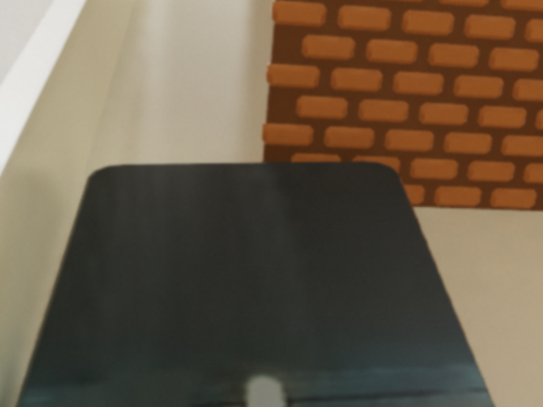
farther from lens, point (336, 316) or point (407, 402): point (336, 316)
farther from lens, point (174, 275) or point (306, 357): point (174, 275)
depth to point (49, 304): 43.5 centimeters
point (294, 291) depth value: 44.4 centimeters
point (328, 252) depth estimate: 48.0 centimeters
